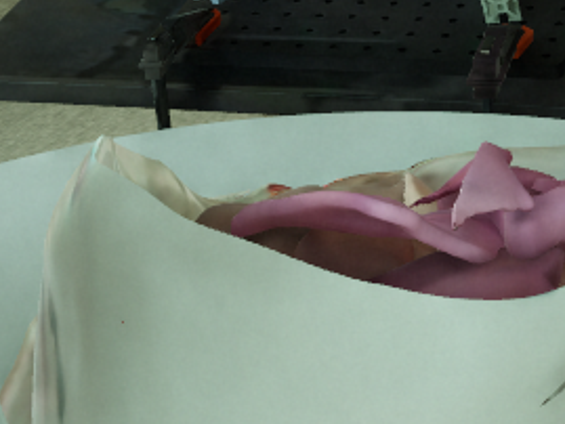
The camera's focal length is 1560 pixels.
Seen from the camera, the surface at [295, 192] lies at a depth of 81.9 centimetres.
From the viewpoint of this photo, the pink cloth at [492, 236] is 74.7 centimetres away.
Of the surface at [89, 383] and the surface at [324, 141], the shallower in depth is the surface at [89, 383].
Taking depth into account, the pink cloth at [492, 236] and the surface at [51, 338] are 21.4 centimetres apart.
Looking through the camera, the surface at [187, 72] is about 115.8 centimetres away.
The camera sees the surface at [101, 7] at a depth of 127.6 centimetres.
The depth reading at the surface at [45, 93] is 117.3 centimetres.
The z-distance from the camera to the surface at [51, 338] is 72.2 centimetres.
